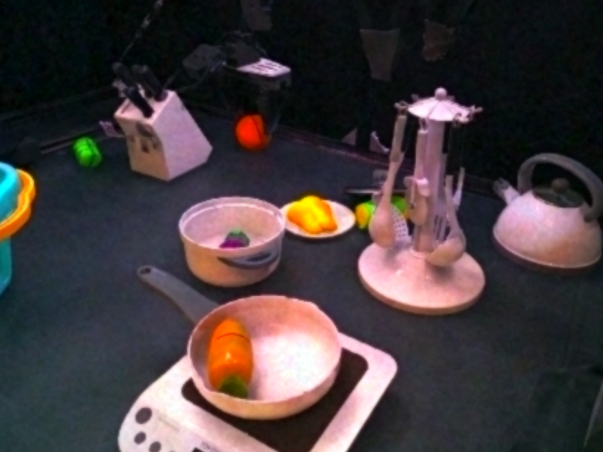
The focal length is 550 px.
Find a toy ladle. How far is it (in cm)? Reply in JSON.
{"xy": [453, 246], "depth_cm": 55.1}
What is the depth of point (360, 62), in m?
0.854
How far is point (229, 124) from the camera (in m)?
1.038
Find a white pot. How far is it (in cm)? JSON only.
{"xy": [246, 212], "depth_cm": 65.7}
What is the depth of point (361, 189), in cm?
69.0
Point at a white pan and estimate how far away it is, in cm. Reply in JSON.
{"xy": [304, 351], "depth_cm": 45.5}
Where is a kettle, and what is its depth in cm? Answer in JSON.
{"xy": [558, 228], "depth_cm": 61.6}
